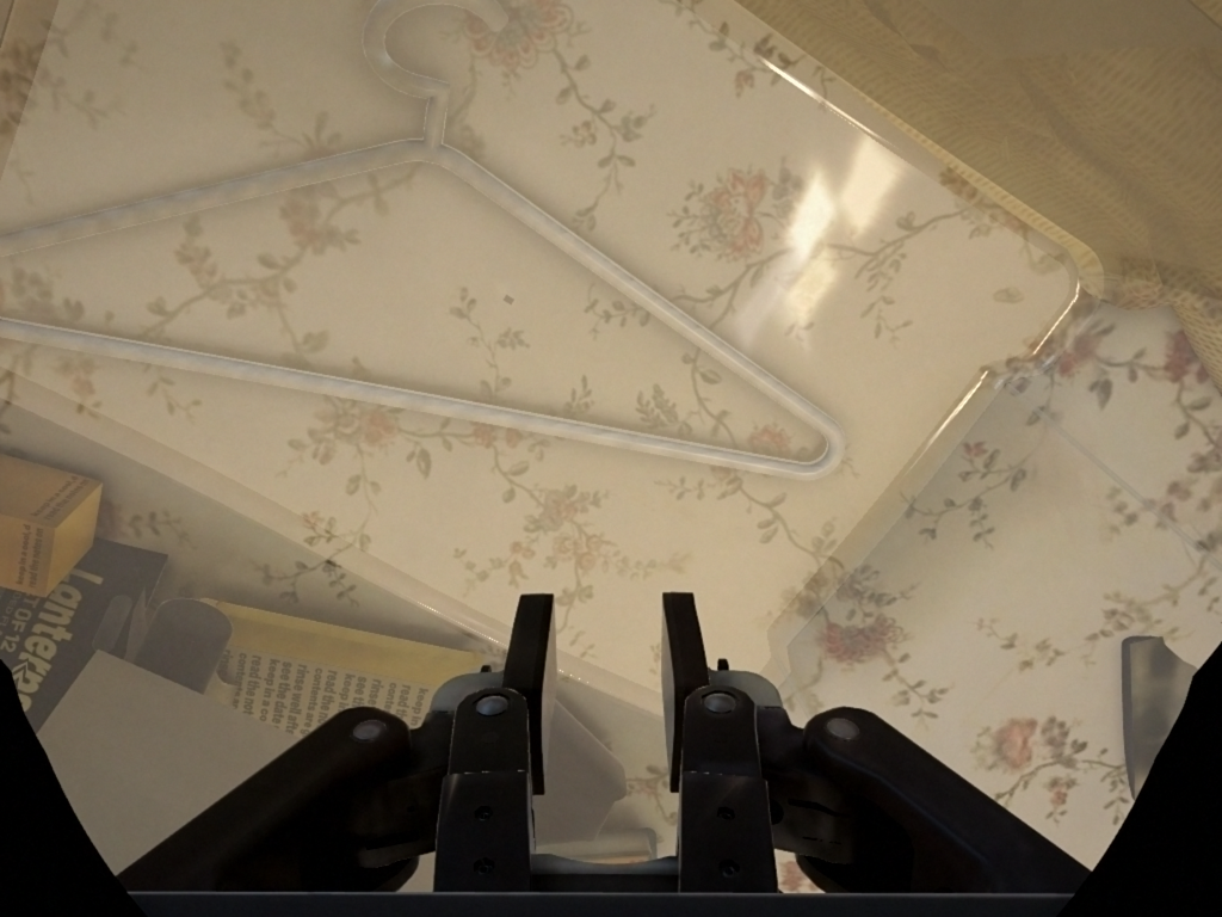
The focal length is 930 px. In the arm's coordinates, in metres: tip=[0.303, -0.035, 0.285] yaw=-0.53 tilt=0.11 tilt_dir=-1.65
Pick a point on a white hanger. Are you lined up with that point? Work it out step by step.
White hanger: pixel (511, 199)
Spot straight below the gripper: (583, 316)
Offset right in the picture ≈ -0.029 m
Offset up in the picture ≈ 0.050 m
Picture right, in the arm's axes = (cos(yaw), sin(yaw)) = (cos(-0.53), sin(-0.53)) = (0.863, -0.506)
Picture up, in the arm's axes = (-sin(yaw), cos(yaw)) = (0.506, 0.863)
Move = offset right × picture right + offset up × picture up = -0.029 × (0.863, -0.506) + 0.050 × (0.506, 0.863) = (0.000, 0.058) m
Goal = tip + move = (0.303, -0.035) + (0.000, 0.058) = (0.303, 0.023) m
Length of the move = √(0.000² + 0.058²) = 0.058 m
Lined up (within 0.02 m)? 0.058 ≥ 0.02, so no
